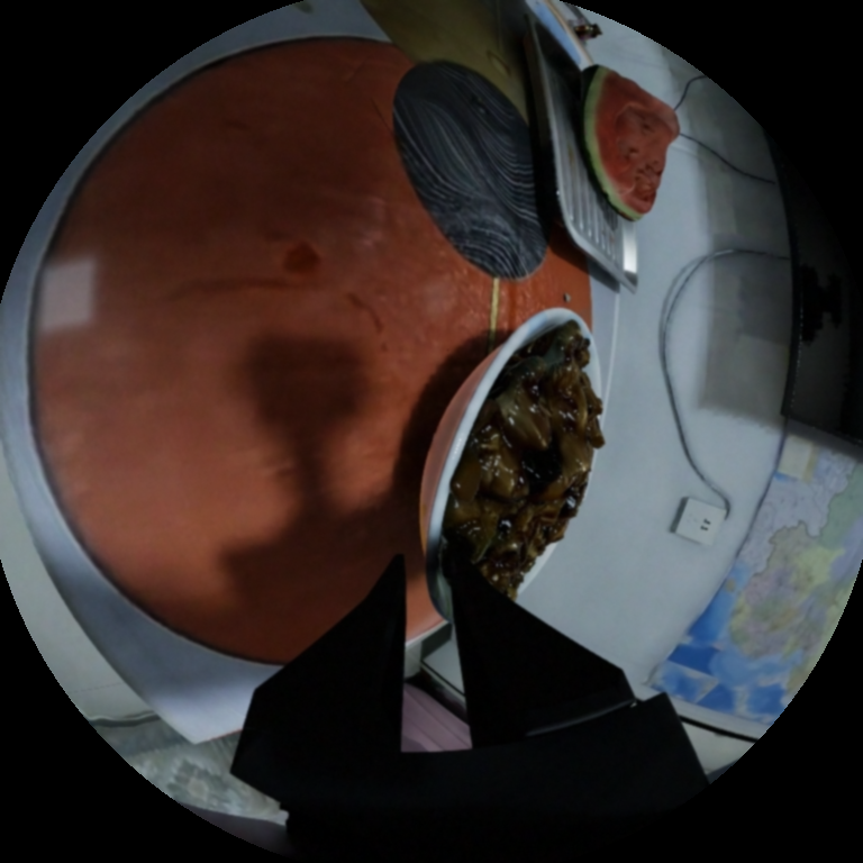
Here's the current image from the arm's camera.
Prompt: Relative to where the hand is now, is the surface at (x=509, y=548) left or right?
Response: right

Prompt: Does reaching the surface at (x=538, y=105) mean moving the hand left or right?
Response: right

Prompt: Tell me the along-axis distance from the gripper's tips to the surface at (x=538, y=105). Write numbers in words.
Response: one hundred forty-nine millimetres

Prompt: The gripper should point straight at the surface at (x=551, y=188). How far must it move in each in-plane direction? Write numbers in words.
Response: right by one hundred one millimetres; up by one hundred ninety-nine millimetres

Prompt: Going 110 millimetres along the direction the fingers point: short of the surface at (x=551, y=188) still?
Response: yes

Prompt: Question for the scene: gripper goes 40 millimetres ahead in its facing direction — is the surface at (x=509, y=548) still beyond it?
Response: no

